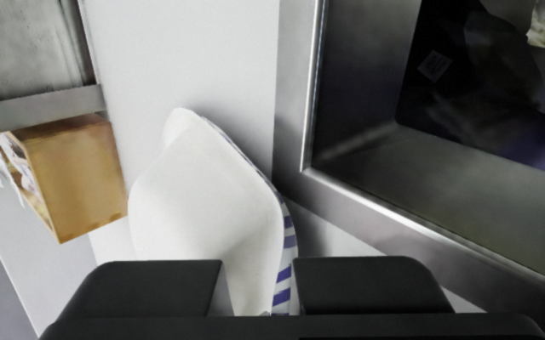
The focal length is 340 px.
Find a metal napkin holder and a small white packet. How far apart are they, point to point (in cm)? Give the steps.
Metal napkin holder: pixel (91, 93), depth ≈ 25.7 cm
Small white packet: pixel (430, 63), depth ≈ 37.6 cm
Offset in the image plane ≈ 31.7 cm
Depth offset = 37.6 - 25.7 = 11.9 cm
Straight-line distance = √(offset in the image plane² + depth offset²) = √(31.7² + 11.9²) = 33.9 cm
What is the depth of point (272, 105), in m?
0.138
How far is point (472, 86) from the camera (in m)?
0.376
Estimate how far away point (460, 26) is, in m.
0.350
